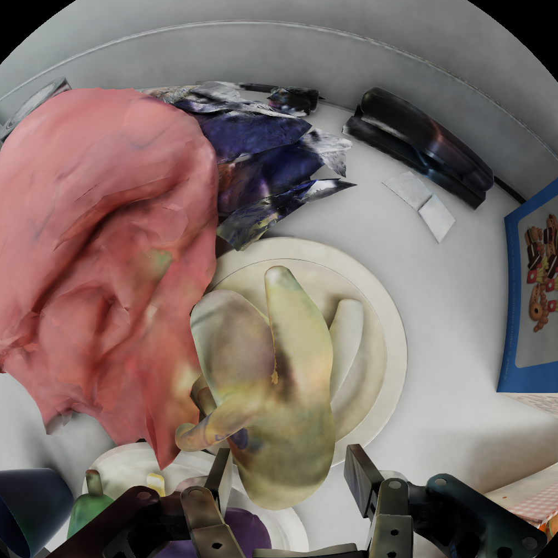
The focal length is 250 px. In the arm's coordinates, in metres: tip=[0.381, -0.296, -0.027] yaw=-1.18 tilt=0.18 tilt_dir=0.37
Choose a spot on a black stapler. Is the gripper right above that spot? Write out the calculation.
Black stapler: pixel (376, 110)
Spot straight below the gripper: (287, 448)
Error right in the image: about 0.088 m
Error up in the image: about 0.274 m
Image right, in the arm's axes = (cos(yaw), sin(yaw)) = (cos(-1.18), sin(-1.18)) = (0.381, -0.925)
Image up, in the arm's axes = (-sin(yaw), cos(yaw)) = (0.925, 0.381)
Move = error right * image right + error up * image up = 0.088 * (0.381, -0.925) + 0.274 * (0.925, 0.381) = (0.287, 0.023) m
Target = tip + move = (0.381, -0.296) + (0.287, 0.023) = (0.668, -0.273) m
Distance to move = sqrt(0.287^2 + 0.023^2) = 0.288 m
Lined up (within 0.02 m)? 0.288 >= 0.02, so no
